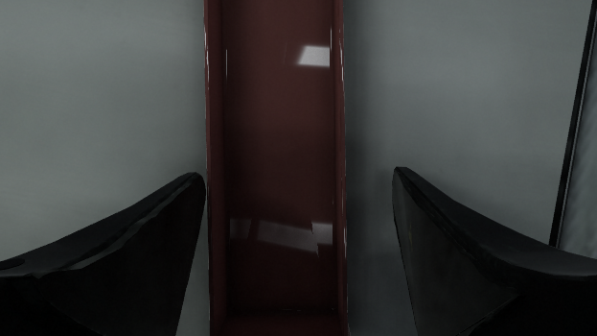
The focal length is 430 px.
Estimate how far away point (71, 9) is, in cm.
16.5
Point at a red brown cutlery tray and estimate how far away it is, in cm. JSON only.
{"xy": [275, 178], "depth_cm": 16.3}
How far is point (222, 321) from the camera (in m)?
0.156
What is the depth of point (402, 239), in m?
0.137
